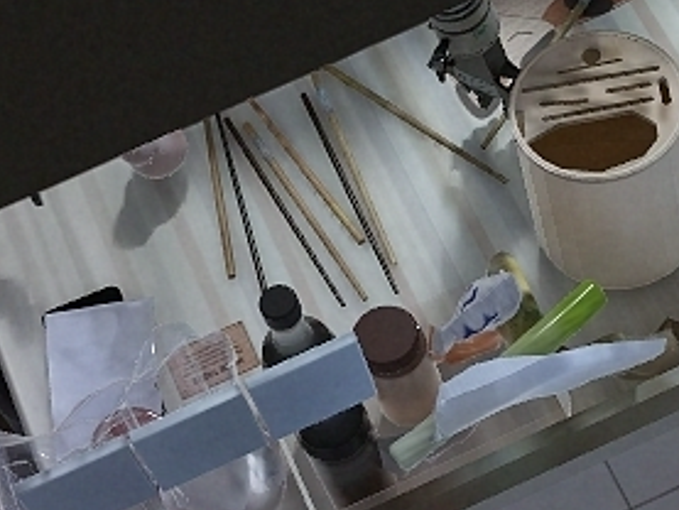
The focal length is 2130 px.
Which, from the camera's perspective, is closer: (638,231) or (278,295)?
(278,295)

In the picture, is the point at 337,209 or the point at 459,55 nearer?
the point at 459,55

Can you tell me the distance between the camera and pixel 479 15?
5.992ft

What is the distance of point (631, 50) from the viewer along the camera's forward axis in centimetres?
181.1

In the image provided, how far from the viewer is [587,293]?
5.797 ft

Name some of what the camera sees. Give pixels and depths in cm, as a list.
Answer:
- cream utensil holder (633, 121): 183.2 cm

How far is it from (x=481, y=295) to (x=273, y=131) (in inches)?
16.24

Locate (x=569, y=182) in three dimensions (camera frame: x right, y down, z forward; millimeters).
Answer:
(192, -60, 1769)

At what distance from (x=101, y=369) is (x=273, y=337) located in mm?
286

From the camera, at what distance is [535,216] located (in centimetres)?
190.1

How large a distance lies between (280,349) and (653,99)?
0.379 m

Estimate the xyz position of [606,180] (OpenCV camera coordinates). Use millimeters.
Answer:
(221, -62, 1753)

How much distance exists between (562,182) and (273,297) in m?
0.271

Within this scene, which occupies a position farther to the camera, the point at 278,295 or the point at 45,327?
the point at 45,327

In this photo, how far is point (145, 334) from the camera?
1969 mm

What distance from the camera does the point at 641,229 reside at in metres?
1.831

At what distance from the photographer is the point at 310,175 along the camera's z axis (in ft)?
6.684

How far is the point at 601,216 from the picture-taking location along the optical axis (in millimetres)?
1808
